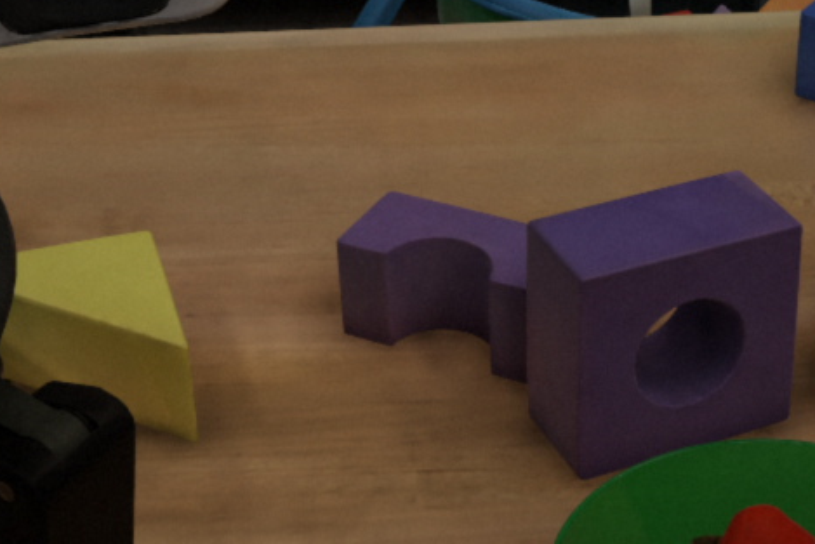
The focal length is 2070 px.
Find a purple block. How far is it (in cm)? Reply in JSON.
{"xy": [657, 378], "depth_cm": 65.8}
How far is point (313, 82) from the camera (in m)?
0.883
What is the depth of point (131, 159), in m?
0.832
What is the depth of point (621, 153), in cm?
82.1
